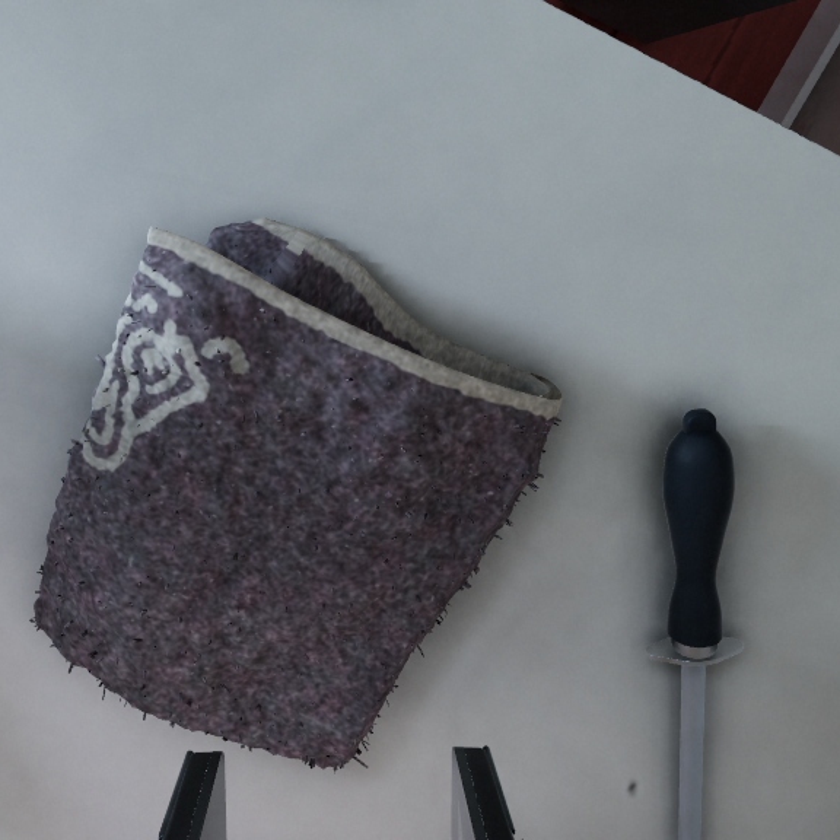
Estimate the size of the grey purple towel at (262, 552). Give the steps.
True span ≈ 19.1 cm
Edge pixels: (188, 729), (376, 282)
Span in pixels = sqrt((376 - 188)^2 + (729 - 282)^2) = 485 px
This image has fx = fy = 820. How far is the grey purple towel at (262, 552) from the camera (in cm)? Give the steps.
Depth = focal length * true span / span in pixels = 820 * 19.1 / 485 = 32.3 cm
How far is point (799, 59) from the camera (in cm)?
93.6
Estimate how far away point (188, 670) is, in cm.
31.8
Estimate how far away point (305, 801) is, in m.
0.39
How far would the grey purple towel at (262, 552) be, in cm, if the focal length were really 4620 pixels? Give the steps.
Depth = focal length * true span / span in pixels = 4620 * 19.1 / 485 = 181.9 cm
